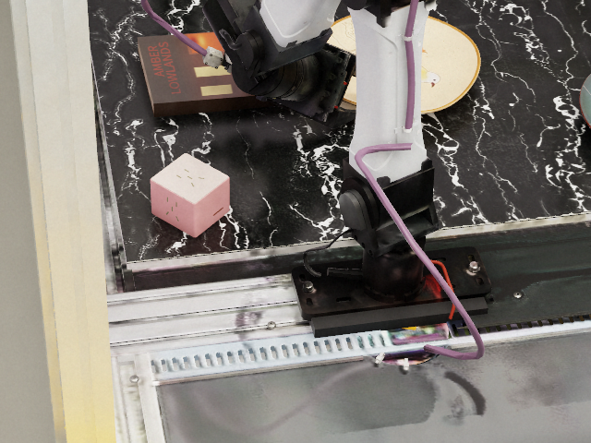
(1) closer one? point (440, 332) / point (53, 26)
Solution: Point (53, 26).
(2) Tell me how far into the scene point (149, 254) sits, measured from the camera. Report lengths in m.
Solution: 1.92 metres.
(3) Which has more distance from the camera: point (464, 363) or point (559, 2)?
Solution: Point (559, 2).
